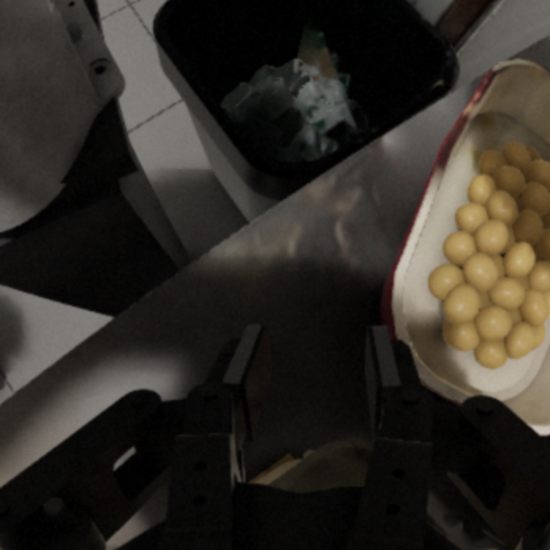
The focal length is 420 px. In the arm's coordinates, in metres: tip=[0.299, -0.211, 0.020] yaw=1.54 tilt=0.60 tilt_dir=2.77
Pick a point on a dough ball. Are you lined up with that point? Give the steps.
Dough ball: pixel (517, 267)
Spot straight below the gripper: (285, 352)
Offset right in the picture ≈ 0.144 m
Offset up in the picture ≈ 0.050 m
Picture right, in the arm's axes = (cos(yaw), sin(yaw)) = (cos(1.54), sin(1.54)) = (0.031, 1.000)
Picture up, in the arm's axes = (-sin(yaw), cos(yaw)) = (-1.000, 0.031)
Move = offset right × picture right + offset up × picture up = 0.144 × (0.031, 1.000) + 0.050 × (-1.000, 0.031) = (-0.046, 0.146) m
Goal = tip + move = (0.299, -0.211) + (-0.046, 0.146) = (0.253, -0.065) m
Distance to move = √((-0.046)² + 0.146²) = 0.153 m
Lined up (within 0.02 m)? 0.153 ≥ 0.02, so no
